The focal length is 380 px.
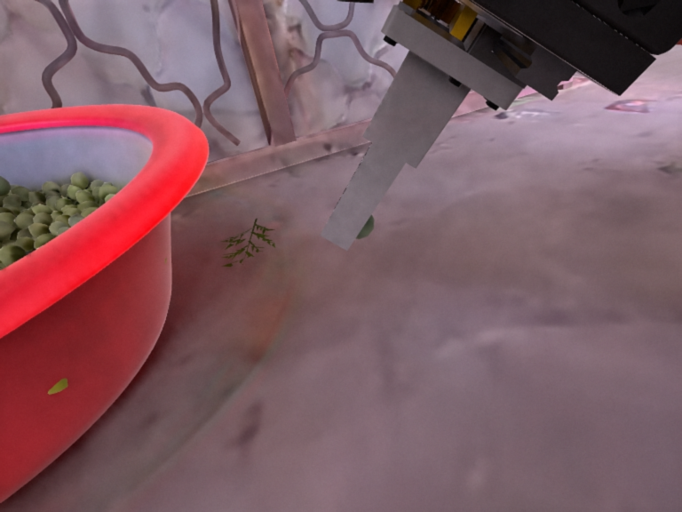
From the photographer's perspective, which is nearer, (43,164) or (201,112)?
(43,164)

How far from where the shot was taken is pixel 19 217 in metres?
0.237

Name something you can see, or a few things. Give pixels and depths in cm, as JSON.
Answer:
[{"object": "metal gate", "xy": [325, 144], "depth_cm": 49.4}]

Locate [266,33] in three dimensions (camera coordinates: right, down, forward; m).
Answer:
(-0.083, -0.248, 0.420)

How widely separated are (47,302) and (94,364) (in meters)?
0.075

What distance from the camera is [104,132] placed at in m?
0.296

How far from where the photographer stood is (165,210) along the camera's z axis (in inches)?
6.01

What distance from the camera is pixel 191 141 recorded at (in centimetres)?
20.2

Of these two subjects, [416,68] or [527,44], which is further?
[416,68]

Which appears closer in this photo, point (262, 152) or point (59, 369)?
point (59, 369)

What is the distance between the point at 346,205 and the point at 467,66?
0.066 meters

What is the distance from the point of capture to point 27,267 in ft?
0.362

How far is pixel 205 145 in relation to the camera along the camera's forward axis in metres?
0.216

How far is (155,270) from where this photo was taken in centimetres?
20.6

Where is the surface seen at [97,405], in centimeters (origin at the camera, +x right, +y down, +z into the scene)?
(-11.9, 7.3, 18.4)

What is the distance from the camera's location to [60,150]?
0.320 meters
